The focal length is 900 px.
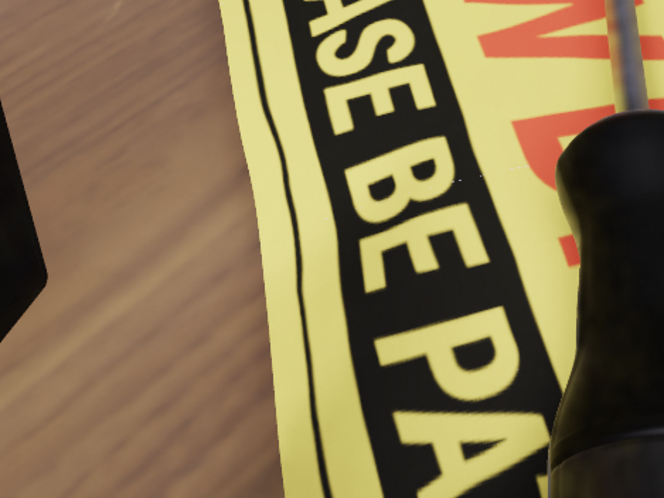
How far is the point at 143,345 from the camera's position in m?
0.17

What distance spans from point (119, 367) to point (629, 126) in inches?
3.71

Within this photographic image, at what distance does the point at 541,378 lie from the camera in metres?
0.14

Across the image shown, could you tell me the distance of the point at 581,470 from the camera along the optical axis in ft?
0.35

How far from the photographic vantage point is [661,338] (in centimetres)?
11.1

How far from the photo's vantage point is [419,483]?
0.14 meters

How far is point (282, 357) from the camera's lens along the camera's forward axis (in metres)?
0.16

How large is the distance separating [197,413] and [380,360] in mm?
31

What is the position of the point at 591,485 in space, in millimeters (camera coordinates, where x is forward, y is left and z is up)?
(104, -30, -27)

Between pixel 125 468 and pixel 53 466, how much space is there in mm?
12

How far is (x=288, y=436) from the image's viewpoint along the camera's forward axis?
148mm

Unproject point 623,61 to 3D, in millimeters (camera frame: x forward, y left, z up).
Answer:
(158, -53, 34)

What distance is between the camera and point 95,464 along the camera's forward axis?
15.4 cm

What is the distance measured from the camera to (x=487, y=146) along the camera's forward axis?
0.17 meters

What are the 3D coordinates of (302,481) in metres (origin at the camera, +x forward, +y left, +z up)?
(0.143, 0.004, -0.035)

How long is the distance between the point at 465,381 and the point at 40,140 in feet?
0.35
